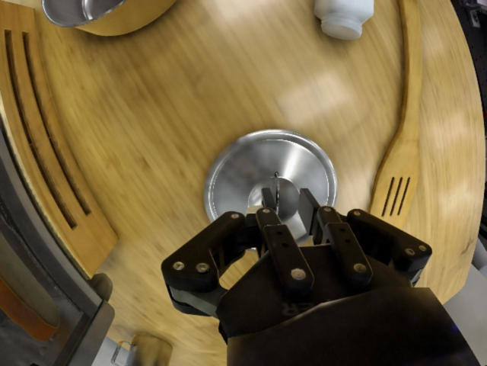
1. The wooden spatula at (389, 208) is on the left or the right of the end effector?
Right.
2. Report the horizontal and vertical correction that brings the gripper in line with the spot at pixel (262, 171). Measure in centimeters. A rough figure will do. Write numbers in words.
Two centimetres to the left and two centimetres up.
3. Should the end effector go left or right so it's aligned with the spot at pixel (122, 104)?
Left.
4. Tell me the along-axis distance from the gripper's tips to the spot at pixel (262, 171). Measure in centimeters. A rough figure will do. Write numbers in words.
One centimetre.
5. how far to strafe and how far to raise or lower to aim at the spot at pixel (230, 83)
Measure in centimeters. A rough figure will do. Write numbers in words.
Four centimetres to the left and nine centimetres up.
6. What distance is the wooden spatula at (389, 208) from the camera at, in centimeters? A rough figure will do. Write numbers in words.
Nineteen centimetres.
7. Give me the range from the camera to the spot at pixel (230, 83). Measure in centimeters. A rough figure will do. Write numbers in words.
Sixteen centimetres.
